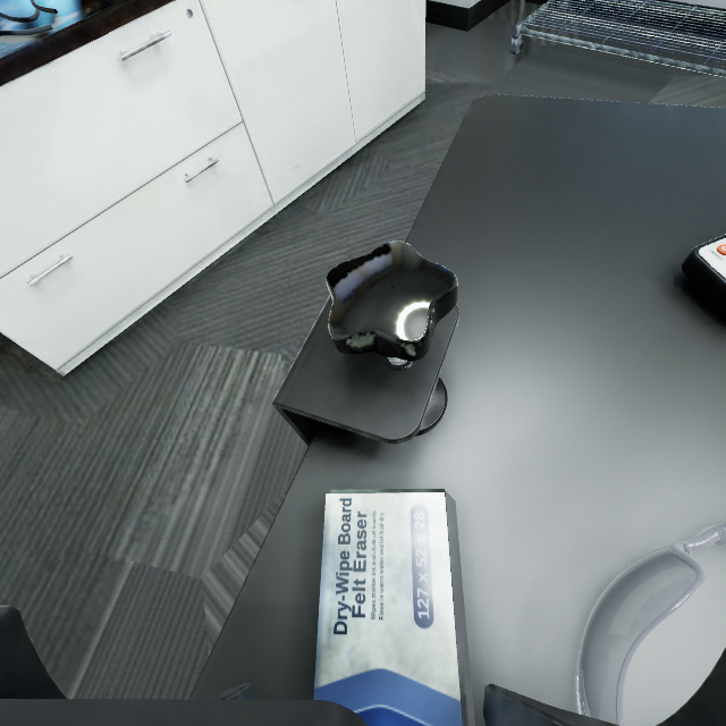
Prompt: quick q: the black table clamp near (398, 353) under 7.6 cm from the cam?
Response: no

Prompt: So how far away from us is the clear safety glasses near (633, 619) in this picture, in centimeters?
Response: It's 13.4 cm away.

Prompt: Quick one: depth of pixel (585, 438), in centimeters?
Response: I'd say 19.7 cm.

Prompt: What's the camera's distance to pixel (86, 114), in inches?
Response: 39.0 in.

